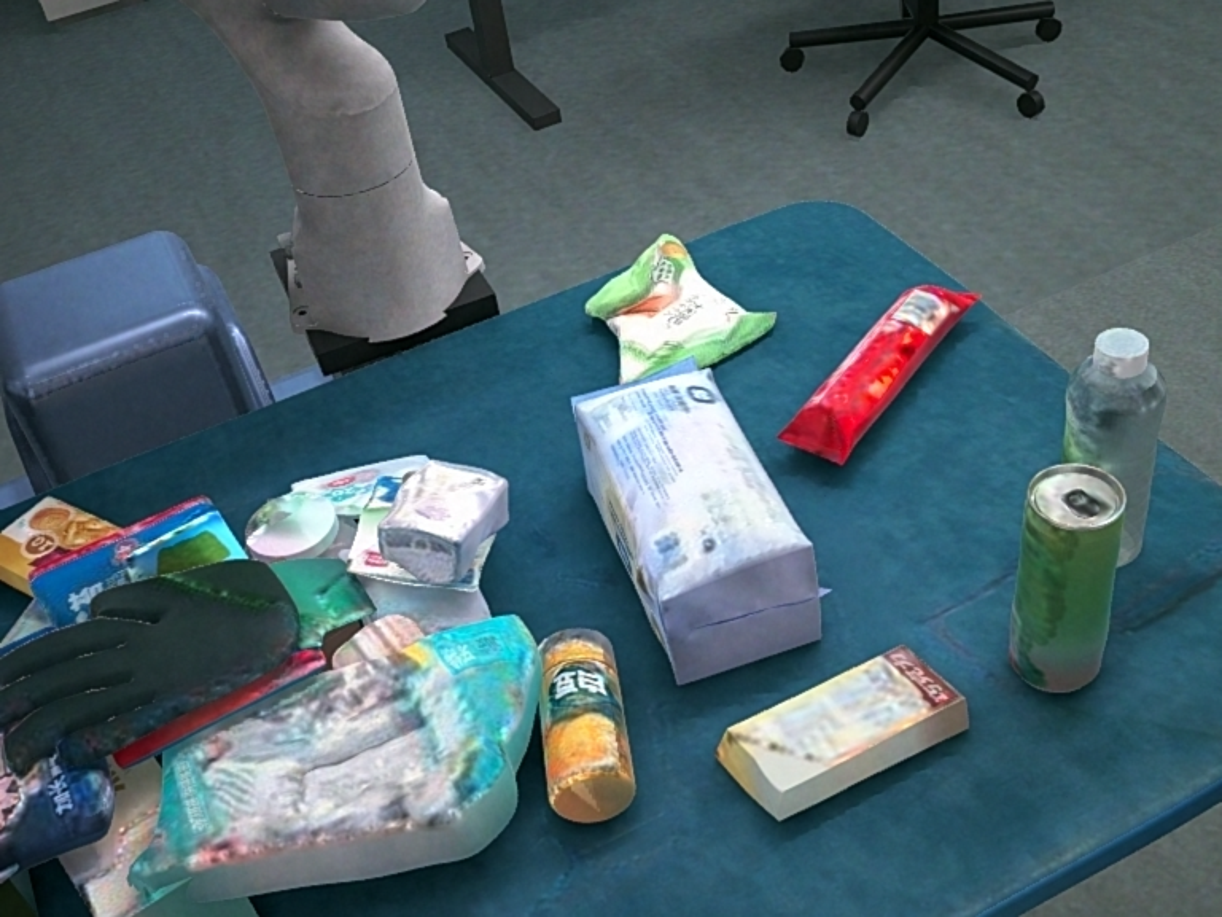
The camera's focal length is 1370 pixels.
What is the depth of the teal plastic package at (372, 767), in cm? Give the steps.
Physical size ≈ 22.2 cm
Opposite edges: (154, 832), (532, 721)
Size in the image = sqrt((532 - 154)^2 + (832 - 721)^2) = 394 px
Distance = focal length * physical size / size in the image = 1370 * 22.2 / 394 = 77.2 cm
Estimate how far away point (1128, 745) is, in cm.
82.5
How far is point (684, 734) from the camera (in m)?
0.876
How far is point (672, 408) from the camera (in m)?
0.970
